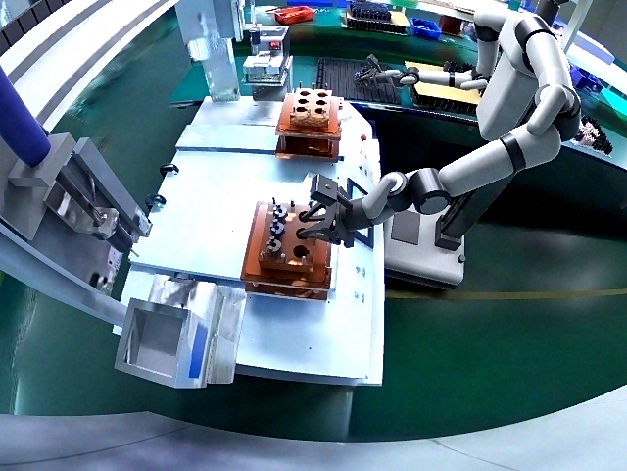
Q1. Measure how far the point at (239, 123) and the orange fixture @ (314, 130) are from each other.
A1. 38.5 centimetres

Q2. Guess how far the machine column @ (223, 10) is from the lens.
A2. 67.5 centimetres

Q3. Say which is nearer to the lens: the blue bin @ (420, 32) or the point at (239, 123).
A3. the point at (239, 123)

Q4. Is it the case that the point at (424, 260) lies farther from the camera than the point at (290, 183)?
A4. yes

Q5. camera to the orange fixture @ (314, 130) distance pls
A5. 83.9 centimetres

